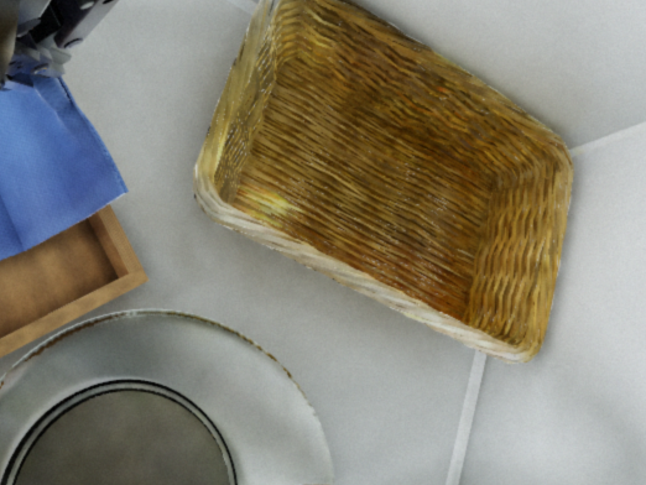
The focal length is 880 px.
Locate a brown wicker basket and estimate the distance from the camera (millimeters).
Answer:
(433, 161), 605 millimeters

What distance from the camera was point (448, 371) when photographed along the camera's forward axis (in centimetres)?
58.7

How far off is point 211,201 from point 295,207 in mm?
100

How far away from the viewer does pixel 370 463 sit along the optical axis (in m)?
0.543

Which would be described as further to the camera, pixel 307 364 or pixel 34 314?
pixel 307 364

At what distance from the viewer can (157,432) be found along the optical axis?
46.8cm

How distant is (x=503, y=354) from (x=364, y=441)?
0.100 m

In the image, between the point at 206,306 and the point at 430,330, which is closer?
the point at 206,306

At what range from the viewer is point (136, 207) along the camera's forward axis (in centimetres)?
49.6

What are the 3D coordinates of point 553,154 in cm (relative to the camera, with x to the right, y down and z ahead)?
(15.6, -6.0, 59.5)

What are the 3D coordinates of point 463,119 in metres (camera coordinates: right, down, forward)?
(0.094, -0.083, 0.591)

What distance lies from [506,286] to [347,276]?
0.145m

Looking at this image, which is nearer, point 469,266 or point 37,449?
point 37,449

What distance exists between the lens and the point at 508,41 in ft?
1.719

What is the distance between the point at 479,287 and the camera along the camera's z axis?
0.599 meters

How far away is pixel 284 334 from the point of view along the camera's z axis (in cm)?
52.9

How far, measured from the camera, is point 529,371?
0.557 meters

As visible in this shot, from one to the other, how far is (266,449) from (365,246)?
5.68 inches
